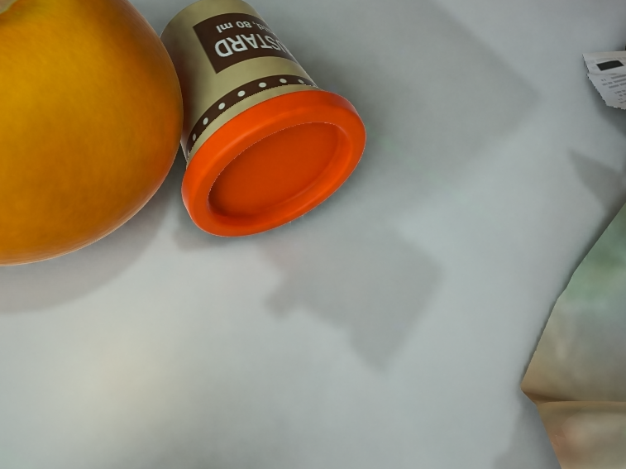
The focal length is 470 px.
Input: Is the spot at (141,20) more remote from the camera than the spot at (97,275)? Return a boolean.
Output: false
Input: Is the spot at (513,194) more remote from the camera than the spot at (321,335)? Return a boolean.
Output: true
Input: Is the spot at (477,93) more remote from the camera than the spot at (394,300)? Return a boolean.
Output: true
Input: depth from camera for the spot at (474,38)
Output: approx. 0.231 metres
Input: Tell me the distance between the spot at (394,300) and the spot at (513,194).
Output: approx. 0.077 metres
